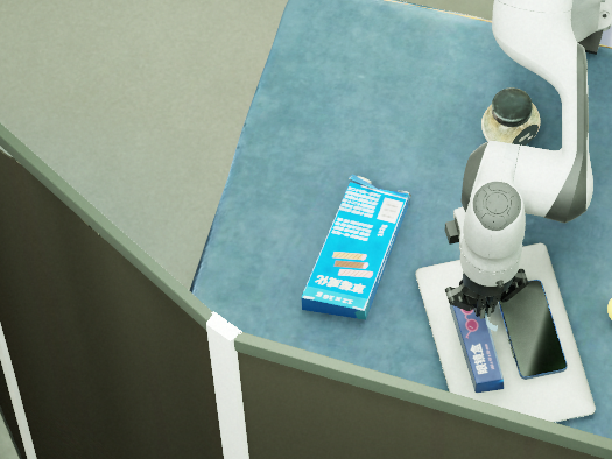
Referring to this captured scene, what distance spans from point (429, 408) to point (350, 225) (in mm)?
1199

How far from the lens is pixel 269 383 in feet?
11.292

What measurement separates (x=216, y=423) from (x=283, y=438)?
0.414 ft

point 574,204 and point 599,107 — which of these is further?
point 599,107

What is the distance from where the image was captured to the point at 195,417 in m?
3.746

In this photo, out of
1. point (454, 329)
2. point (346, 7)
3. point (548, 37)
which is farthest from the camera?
point (346, 7)

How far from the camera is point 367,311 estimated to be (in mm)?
4492

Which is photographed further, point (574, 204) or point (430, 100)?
point (430, 100)

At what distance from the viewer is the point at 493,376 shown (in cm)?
439.2

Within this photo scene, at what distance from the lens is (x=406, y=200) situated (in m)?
4.549

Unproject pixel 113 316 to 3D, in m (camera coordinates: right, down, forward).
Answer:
(-0.244, 0.110, 3.658)

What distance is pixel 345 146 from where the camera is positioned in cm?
464.8

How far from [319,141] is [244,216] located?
18.1cm

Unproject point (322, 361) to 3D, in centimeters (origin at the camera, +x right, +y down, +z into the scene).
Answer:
(1.9, 15.3, 333.9)

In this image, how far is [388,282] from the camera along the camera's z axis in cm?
453.0

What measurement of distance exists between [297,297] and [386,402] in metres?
1.153

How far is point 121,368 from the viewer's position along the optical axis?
12.476 ft

